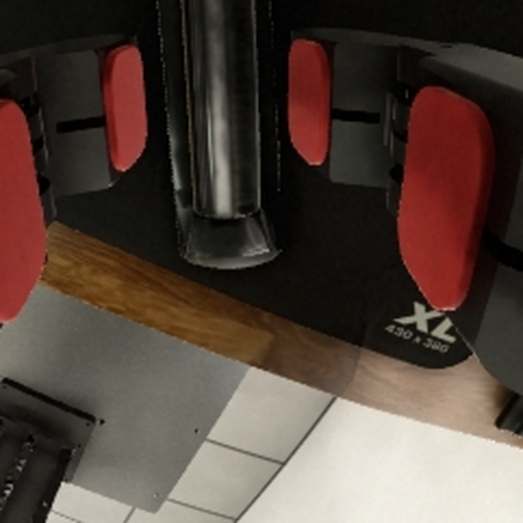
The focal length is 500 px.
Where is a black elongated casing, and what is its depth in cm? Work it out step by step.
Position in the image: (222, 126)
Edges: (184, 45), (255, 40)
Span in the image = sqrt((255 - 184)**2 + (45 - 40)**2) = 71 px
Actual span ~ 2.8 cm
Depth = focal length * actual span / span in the image = 500 * 2.8 / 71 = 19.7 cm
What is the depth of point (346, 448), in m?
0.986
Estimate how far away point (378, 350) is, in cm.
24.7
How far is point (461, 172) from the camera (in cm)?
6.4
